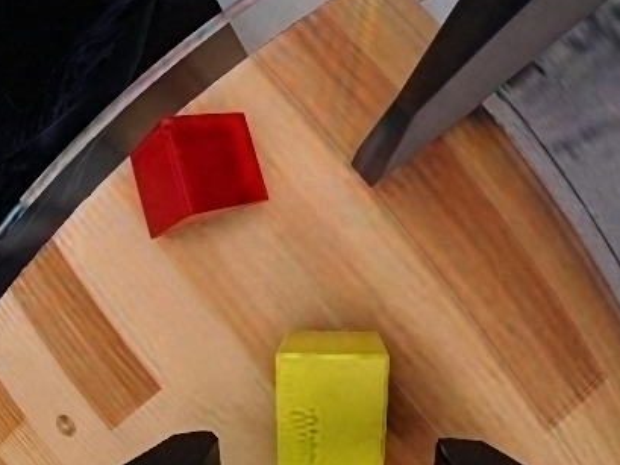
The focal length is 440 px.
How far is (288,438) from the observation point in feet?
0.33

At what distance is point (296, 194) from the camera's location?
13.1 centimetres

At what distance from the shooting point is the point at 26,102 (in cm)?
21.1

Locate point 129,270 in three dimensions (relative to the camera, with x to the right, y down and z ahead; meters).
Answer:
(-0.058, 0.011, 0.133)

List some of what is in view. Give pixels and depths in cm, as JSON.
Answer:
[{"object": "red triangular block", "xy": [184, 162], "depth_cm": 11.4}, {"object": "yellow block", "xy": [320, 370], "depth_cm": 10.2}]

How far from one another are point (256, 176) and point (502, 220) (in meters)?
0.08

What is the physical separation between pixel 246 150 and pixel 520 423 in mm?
126

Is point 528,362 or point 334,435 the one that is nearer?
point 334,435

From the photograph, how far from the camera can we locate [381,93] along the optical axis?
0.430 feet

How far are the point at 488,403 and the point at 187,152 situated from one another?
0.12 meters

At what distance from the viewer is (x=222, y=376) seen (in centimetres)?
13.1

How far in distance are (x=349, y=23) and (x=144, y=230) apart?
93 mm

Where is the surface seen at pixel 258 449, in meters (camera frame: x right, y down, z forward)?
(-0.017, 0.070, 0.130)

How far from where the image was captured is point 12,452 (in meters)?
0.13

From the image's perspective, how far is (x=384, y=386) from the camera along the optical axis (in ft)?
0.33

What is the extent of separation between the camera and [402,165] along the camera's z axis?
130mm
